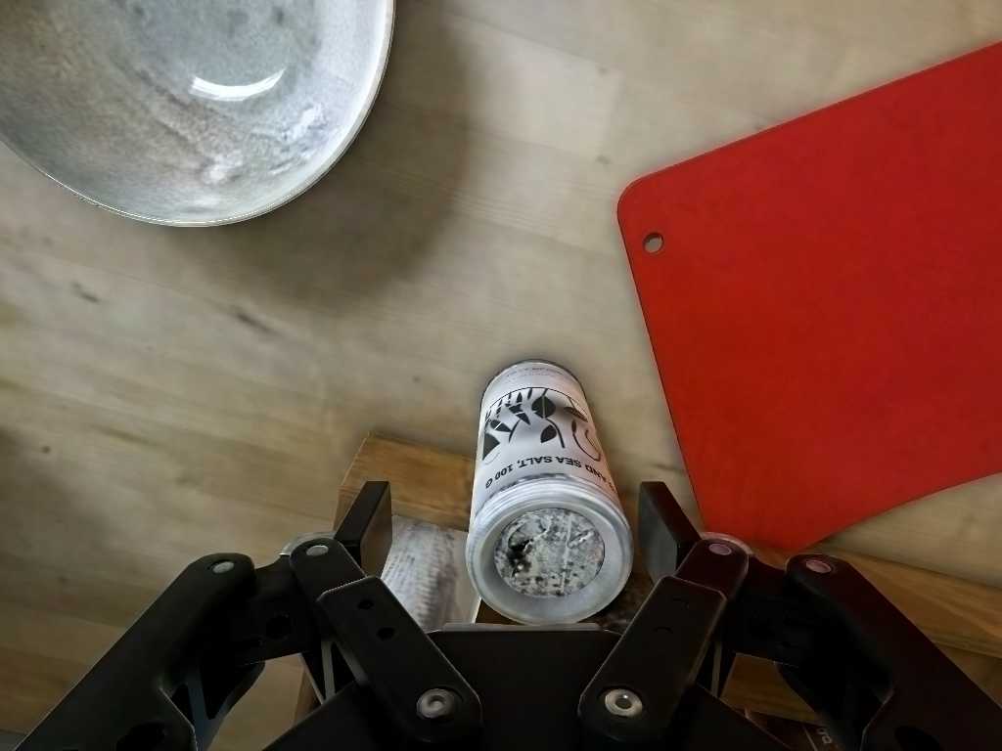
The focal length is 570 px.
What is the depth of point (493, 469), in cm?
17.8
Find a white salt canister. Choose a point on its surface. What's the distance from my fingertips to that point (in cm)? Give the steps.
Where the fingertips would meet: at (513, 497), depth ≈ 18.1 cm
White salt canister: at (541, 561), depth ≈ 16.7 cm
Forward = object depth − fingertip depth = 16.7 − 18.1 = -1.4 cm
Right of the fingertips ≈ 0.8 cm
Down from the fingertips ≈ 1.6 cm
Total distance = √(forward² + right² + down²) = √((-1.4)² + 0.8² + 1.6²) = 2.3 cm
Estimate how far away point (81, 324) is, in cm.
25.3
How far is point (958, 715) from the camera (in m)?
0.082
